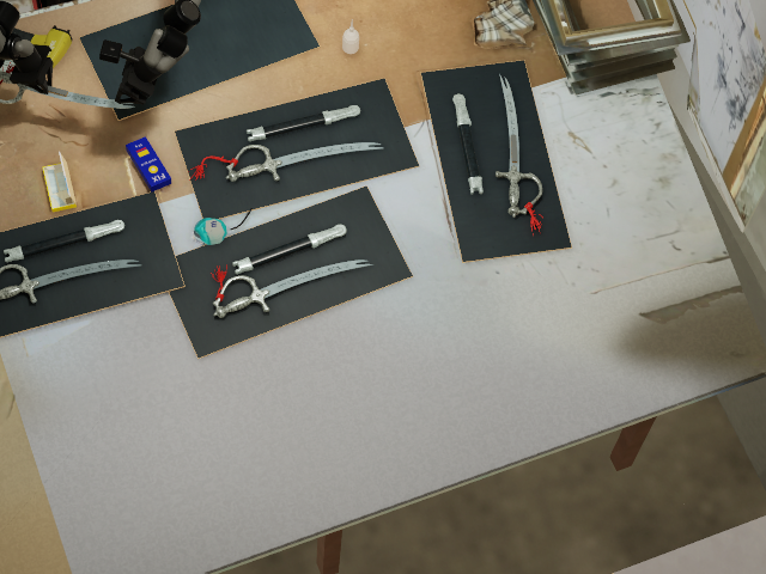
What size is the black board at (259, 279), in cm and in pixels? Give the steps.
True size ≈ 52.1 cm
Edges: (177, 311), (390, 229)
Apparent size = √((390 − 177)² + (311 − 229)²) = 228 px
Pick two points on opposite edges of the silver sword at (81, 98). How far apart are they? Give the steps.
True size ≈ 18.6 cm
Edges: (48, 91), (128, 108)
Apparent size = √((128 − 48)² + (108 − 91)²) = 82 px
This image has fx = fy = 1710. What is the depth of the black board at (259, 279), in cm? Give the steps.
Distance from the camera = focal length × true size / apparent size = 1710 × 52.1 / 228 = 390.8 cm
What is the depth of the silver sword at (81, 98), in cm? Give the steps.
Distance from the camera = focal length × true size / apparent size = 1710 × 18.6 / 82 = 387.9 cm
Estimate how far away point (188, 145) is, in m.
3.99
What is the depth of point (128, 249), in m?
3.86
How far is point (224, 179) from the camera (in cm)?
395.5
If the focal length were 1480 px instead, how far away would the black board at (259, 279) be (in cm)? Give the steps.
Distance from the camera = focal length × true size / apparent size = 1480 × 52.1 / 228 = 338.2 cm
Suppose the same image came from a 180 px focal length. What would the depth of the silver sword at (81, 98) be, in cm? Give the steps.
Distance from the camera = focal length × true size / apparent size = 180 × 18.6 / 82 = 40.8 cm
